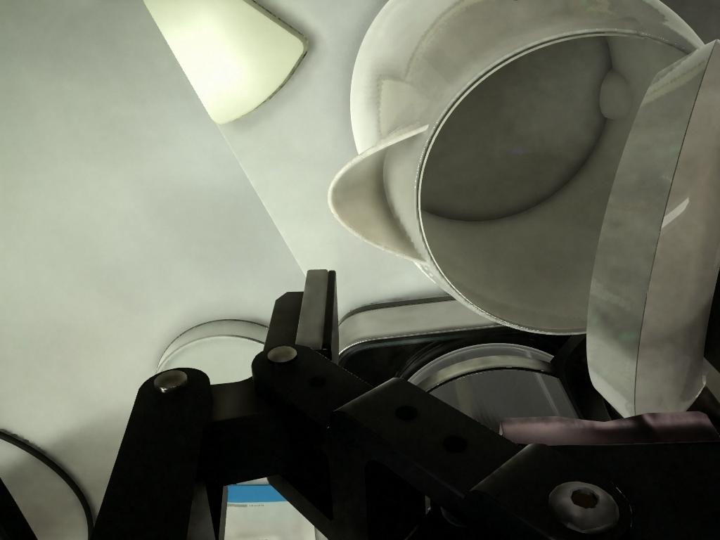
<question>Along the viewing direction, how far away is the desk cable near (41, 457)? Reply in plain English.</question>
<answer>From where the picture was taken, the desk cable near (41, 457) is about 67.2 cm away.</answer>
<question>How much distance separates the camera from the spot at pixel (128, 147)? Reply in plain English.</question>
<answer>Measured from the camera, the spot at pixel (128, 147) is 54.2 cm away.</answer>
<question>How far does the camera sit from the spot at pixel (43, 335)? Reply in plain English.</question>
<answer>The depth at the spot at pixel (43, 335) is 61.9 cm.</answer>
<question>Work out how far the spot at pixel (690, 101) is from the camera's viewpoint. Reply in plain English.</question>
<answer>As far as I can tell, the spot at pixel (690, 101) is 13.3 cm from the camera.</answer>
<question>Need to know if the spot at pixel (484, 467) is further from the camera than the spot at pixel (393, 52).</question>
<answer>No</answer>
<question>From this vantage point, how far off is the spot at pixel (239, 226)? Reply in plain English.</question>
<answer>The spot at pixel (239, 226) sits 57.1 cm from the camera.</answer>
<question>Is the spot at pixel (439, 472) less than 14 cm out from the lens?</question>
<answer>Yes</answer>
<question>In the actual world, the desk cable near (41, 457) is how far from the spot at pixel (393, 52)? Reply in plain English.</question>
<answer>A string stretched from the desk cable near (41, 457) to the spot at pixel (393, 52) would measure 60.7 cm.</answer>
